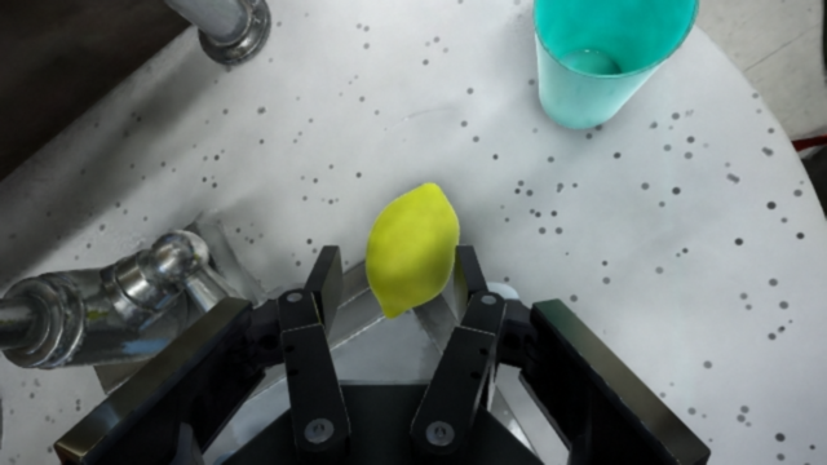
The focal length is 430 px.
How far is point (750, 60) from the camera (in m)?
0.693
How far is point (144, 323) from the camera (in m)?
0.188
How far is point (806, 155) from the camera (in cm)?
66.5
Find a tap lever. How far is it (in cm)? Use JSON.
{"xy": [173, 249], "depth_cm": 17.9}
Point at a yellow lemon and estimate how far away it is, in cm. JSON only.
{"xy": [401, 247], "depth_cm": 17.4}
